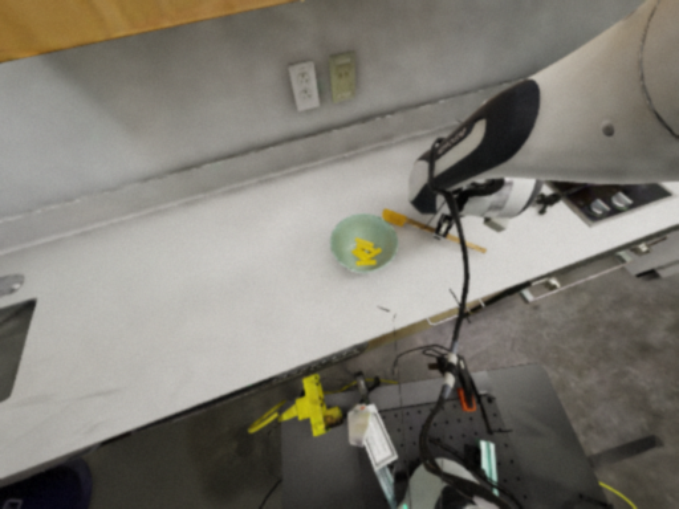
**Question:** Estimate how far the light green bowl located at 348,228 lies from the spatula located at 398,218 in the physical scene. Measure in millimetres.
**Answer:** About 155 mm.

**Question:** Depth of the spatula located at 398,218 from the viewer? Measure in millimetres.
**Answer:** Close to 673 mm.

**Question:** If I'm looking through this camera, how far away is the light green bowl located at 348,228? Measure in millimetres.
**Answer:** Somewhere near 635 mm.

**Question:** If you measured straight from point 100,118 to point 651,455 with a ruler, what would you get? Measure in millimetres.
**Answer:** 2429 mm or so.

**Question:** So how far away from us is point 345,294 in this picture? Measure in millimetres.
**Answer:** The depth is 606 mm.

